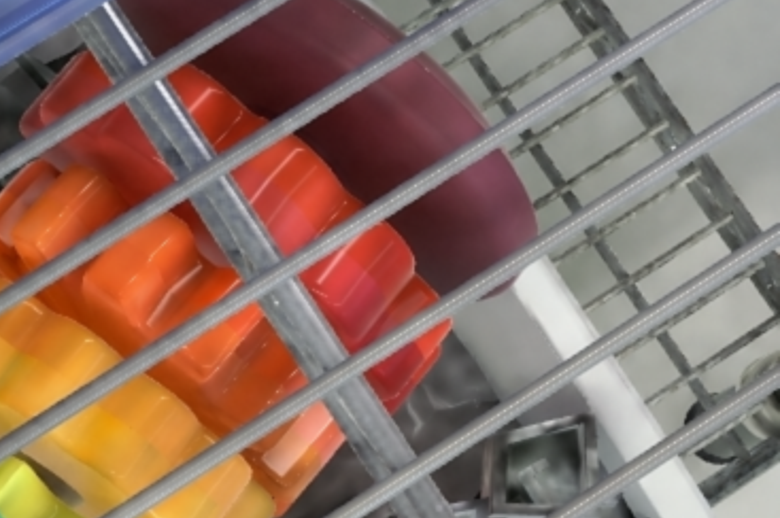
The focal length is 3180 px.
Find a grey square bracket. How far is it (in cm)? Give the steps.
Pixel: (509, 457)
Opposite edges: (480, 486), (596, 457)
Size in the image = √((596 − 480)² + (486 − 457)²) = 120 px
Actual size ≈ 3.7 cm
Depth = focal length × actual size / size in the image = 3180 × 3.7 / 120 = 98.0 cm
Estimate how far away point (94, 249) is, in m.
0.533
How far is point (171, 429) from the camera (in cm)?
88.2
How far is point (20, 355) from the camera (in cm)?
89.0
